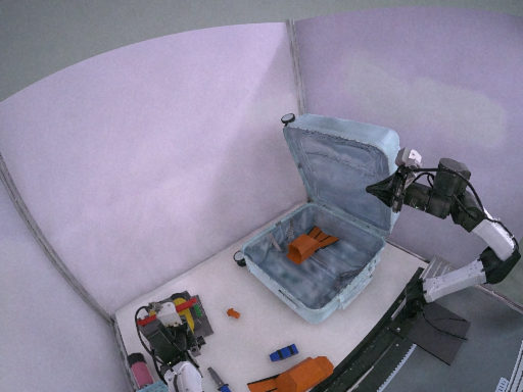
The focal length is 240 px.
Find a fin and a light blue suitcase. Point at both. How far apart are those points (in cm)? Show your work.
Fin: pixel (310, 247), depth ≈ 93.5 cm
Light blue suitcase: pixel (340, 147), depth ≈ 72.9 cm
Difference in the image plane ≈ 36.0 cm
Depth difference = 93.5 − 72.9 = 20.6 cm
Straight-line distance = √(difference in the image plane² + depth difference²) = √(36.0² + 20.6²) = 41.5 cm
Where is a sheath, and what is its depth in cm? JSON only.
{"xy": [284, 353], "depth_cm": 63.3}
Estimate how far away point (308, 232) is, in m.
1.07
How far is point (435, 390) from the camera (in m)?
0.41
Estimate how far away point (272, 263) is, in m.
0.96
